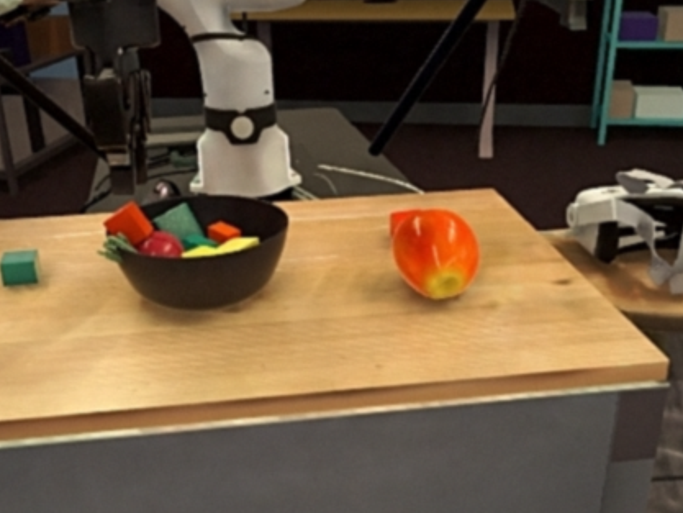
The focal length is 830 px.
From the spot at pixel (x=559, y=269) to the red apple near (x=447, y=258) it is 15.5 centimetres.
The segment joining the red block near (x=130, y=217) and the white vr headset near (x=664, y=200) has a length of 73.5 centimetres.
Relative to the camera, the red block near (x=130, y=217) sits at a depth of 75.4 centimetres.
